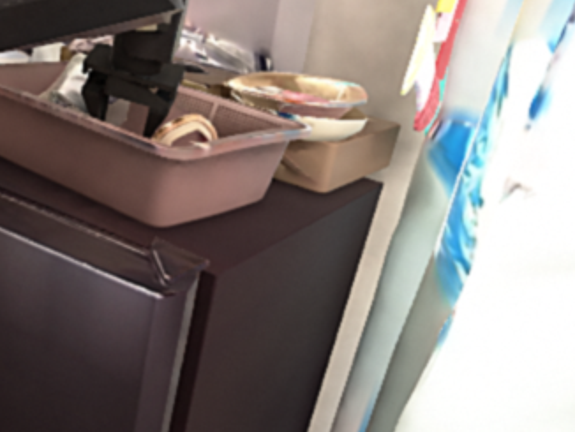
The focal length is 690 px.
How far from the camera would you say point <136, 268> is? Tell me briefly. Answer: Point <136, 268> sits about 0.601 meters away.
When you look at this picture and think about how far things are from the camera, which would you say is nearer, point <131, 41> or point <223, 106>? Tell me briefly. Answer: Point <131, 41>, I think.
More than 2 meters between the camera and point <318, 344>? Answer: No
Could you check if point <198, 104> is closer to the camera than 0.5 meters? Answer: No
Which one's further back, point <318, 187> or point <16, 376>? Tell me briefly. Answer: Point <318, 187>, I'd say.
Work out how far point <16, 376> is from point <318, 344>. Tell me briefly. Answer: It's about 0.481 meters.
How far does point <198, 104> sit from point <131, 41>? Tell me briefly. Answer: Best guess: 0.196 meters.
